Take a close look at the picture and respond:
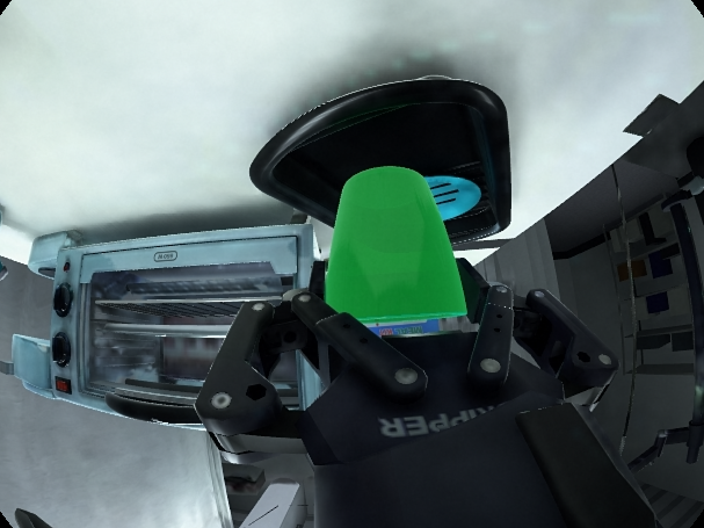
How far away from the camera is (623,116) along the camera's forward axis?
0.13 metres

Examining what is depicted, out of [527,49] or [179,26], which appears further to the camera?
[527,49]

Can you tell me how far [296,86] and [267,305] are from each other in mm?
109

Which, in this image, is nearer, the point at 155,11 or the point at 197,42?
the point at 155,11

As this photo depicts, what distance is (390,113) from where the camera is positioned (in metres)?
0.15

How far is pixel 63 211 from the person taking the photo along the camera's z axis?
0.666 ft

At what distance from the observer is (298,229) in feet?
0.80

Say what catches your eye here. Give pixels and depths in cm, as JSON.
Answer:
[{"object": "green cup", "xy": [398, 210], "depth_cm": 13.6}]

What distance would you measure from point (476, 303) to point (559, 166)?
0.18 meters

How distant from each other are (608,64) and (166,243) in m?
0.36

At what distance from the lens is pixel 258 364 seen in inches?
3.71

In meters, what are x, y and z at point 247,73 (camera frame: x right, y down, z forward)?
(-0.051, -0.093, 0.118)

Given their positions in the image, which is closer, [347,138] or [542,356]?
[542,356]

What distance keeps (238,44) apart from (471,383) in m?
0.16

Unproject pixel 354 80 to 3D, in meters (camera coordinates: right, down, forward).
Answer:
(0.001, -0.093, 0.131)

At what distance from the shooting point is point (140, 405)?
0.534 ft

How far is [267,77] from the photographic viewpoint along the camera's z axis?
4.83 inches

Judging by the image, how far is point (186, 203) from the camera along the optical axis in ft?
0.79
